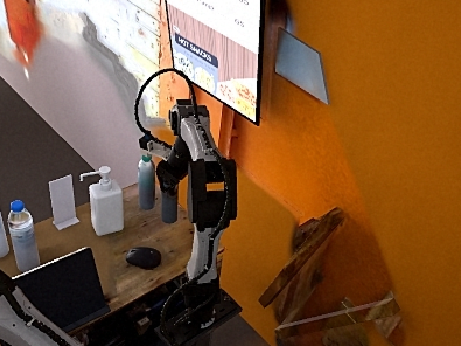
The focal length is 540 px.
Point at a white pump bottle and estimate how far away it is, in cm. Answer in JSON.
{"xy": [112, 214], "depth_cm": 147.0}
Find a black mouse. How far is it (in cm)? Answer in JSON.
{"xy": [137, 257], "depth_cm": 142.9}
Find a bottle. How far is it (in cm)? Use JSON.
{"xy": [142, 167], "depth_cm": 150.5}
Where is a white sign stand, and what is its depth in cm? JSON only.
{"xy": [64, 218], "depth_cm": 151.8}
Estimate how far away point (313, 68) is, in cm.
178.2
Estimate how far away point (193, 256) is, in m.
1.19
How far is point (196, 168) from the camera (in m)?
1.02
